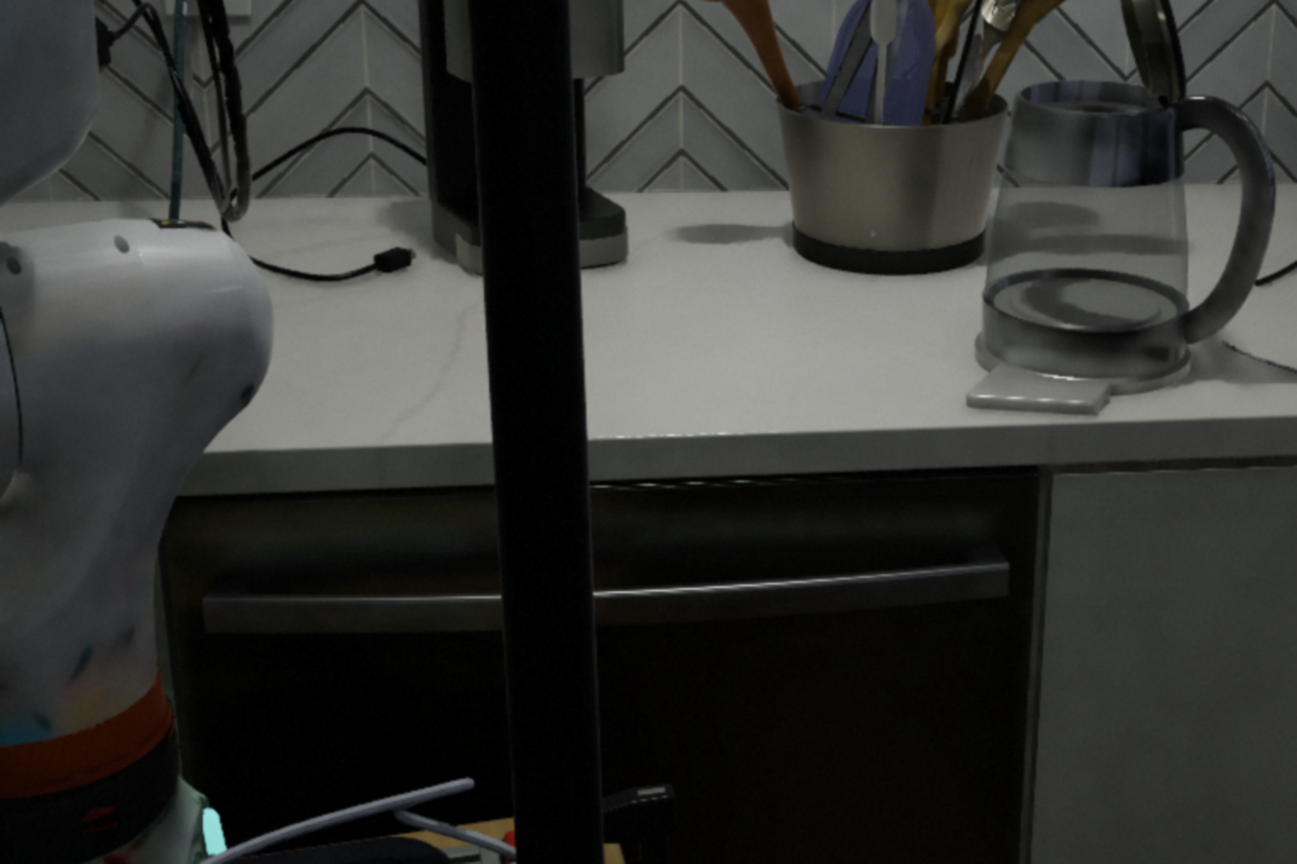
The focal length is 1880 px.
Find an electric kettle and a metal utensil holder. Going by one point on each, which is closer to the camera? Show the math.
Electric kettle: at (1072, 266), depth ≈ 134.2 cm
Metal utensil holder: at (900, 191), depth ≈ 159.4 cm
Compare the depths: 134.2 < 159.4
Closer: electric kettle
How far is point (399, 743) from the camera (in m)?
1.343
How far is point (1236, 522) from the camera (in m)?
1.385
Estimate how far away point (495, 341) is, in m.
0.677
